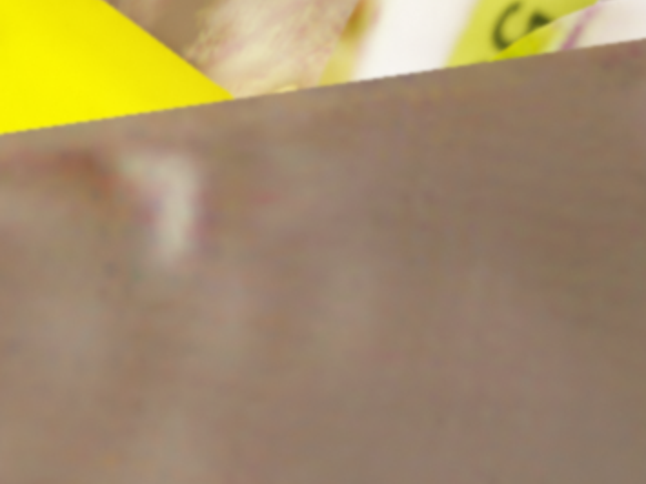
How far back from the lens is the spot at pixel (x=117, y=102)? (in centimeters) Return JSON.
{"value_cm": 48.3}
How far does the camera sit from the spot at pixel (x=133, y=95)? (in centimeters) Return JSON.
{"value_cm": 48.3}
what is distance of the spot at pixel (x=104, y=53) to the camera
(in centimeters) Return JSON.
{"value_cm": 48.0}
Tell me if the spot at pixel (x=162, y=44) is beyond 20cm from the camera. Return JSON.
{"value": true}
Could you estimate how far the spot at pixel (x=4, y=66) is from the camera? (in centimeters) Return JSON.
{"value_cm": 48.2}
